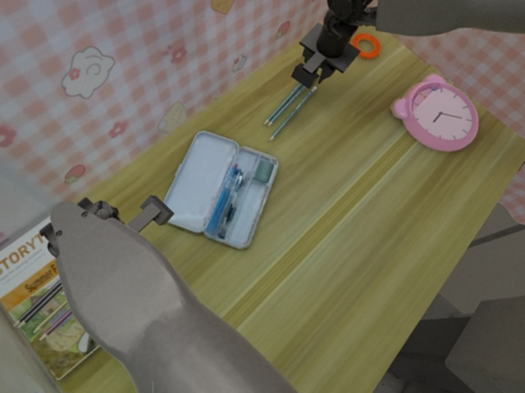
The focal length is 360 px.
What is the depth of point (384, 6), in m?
0.549
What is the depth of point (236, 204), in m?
0.717
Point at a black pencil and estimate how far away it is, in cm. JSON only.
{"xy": [59, 287], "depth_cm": 61.3}
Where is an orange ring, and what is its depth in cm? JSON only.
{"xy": [369, 56], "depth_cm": 88.1}
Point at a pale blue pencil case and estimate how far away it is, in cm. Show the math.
Pixel: (192, 205)
Edges: (176, 172), (263, 205)
Span in pixels = √((263 - 176)² + (205 - 172)²) = 93 px
Actual span ≈ 18.5 cm
Distance from the camera = focal length × actual span / span in pixels = 360 × 18.5 / 93 = 71.6 cm
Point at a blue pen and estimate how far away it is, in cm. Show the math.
Pixel: (221, 198)
Edges: (207, 232), (236, 163)
Span in pixels = √((236 - 207)² + (232 - 163)²) = 75 px
Actual span ≈ 15.2 cm
Distance from the camera = focal length × actual span / span in pixels = 360 × 15.2 / 75 = 73.0 cm
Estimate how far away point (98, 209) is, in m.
0.395
